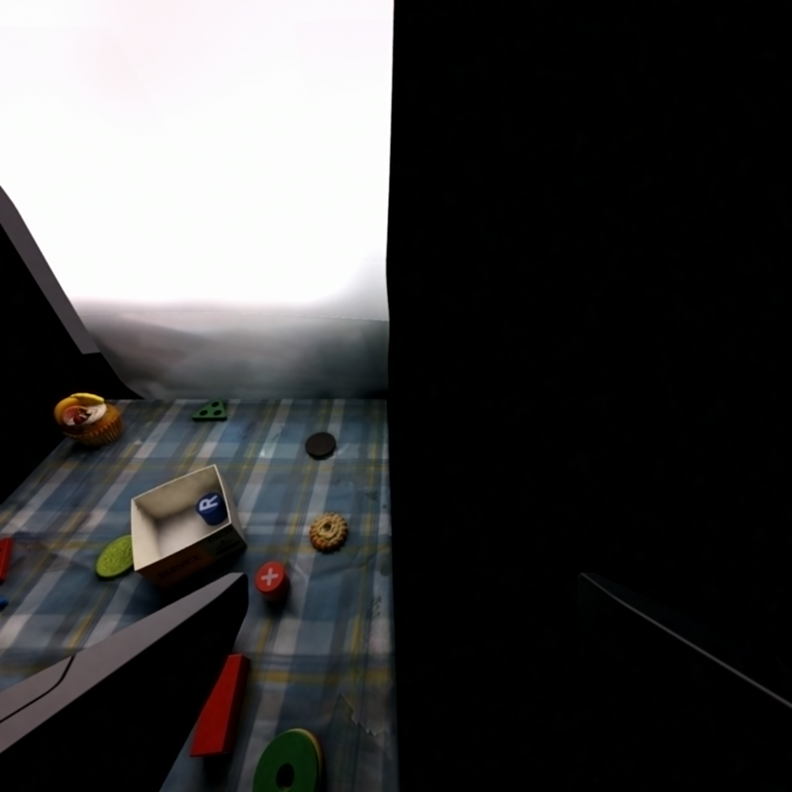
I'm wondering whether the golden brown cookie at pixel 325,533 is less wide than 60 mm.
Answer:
yes
